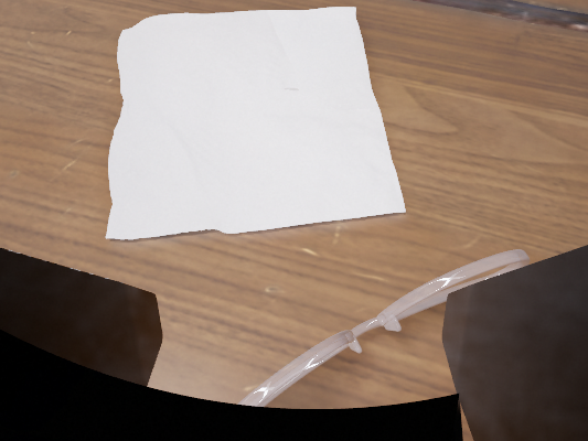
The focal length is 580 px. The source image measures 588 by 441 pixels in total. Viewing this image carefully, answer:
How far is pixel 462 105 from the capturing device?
30.1 cm

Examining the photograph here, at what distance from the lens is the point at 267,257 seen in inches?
10.30

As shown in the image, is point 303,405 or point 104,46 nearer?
point 303,405

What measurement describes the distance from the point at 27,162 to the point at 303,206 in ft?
0.478

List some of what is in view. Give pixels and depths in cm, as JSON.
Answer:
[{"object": "white tissue", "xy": [252, 98], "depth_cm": 31.2}, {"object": "clear glasses", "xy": [520, 257], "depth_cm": 20.2}]

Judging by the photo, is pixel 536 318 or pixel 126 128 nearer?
pixel 536 318

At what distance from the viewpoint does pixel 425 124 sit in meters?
0.296

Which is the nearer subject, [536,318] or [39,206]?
[536,318]

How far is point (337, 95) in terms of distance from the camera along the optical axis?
1.011 feet

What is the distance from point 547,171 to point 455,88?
6.7cm

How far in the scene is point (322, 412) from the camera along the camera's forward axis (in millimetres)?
17

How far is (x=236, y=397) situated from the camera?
0.752 feet

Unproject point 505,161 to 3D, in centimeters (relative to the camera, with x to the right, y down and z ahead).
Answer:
(10.3, -2.9, 28.0)

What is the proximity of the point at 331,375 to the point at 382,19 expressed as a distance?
0.215 meters

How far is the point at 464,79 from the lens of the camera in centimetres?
31.1

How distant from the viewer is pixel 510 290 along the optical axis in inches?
3.08

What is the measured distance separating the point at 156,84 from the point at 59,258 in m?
0.111

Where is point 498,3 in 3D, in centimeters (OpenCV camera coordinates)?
(12.1, -12.9, 34.1)
